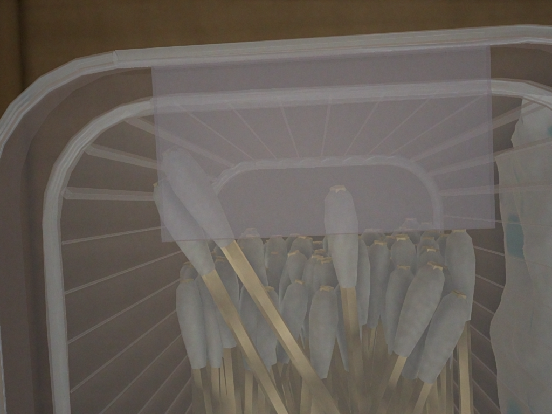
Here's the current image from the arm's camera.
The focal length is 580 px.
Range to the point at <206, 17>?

157 millimetres

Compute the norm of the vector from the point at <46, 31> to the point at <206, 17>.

44 millimetres

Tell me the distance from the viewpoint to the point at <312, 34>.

157 millimetres

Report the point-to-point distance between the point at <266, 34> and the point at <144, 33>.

33 millimetres

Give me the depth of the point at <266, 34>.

157 millimetres

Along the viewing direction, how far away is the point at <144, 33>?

158 millimetres

